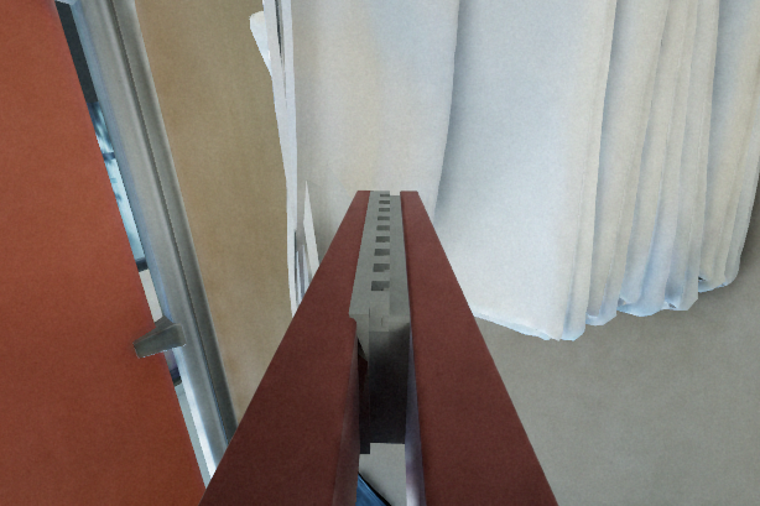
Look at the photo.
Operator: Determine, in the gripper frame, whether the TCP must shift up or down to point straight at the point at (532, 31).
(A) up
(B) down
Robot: (A)
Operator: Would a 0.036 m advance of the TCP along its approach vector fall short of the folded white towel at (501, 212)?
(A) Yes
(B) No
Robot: (A)
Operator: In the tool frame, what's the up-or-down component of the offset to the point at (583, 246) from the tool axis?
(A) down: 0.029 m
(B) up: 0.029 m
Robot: (A)
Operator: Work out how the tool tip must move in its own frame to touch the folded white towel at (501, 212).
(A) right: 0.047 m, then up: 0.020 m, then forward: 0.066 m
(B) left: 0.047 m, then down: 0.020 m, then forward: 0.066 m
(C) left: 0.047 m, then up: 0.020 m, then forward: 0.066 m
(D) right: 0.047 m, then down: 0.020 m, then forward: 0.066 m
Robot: (D)
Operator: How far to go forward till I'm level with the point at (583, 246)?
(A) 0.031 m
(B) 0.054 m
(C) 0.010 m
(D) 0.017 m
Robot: (B)
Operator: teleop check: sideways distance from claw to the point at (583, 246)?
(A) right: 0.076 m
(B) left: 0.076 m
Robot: (A)
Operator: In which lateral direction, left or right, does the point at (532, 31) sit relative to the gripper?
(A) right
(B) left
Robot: (A)
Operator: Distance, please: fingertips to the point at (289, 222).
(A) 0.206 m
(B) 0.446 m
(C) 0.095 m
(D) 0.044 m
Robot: (D)
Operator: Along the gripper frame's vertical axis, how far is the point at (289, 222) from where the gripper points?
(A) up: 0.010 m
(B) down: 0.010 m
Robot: (B)
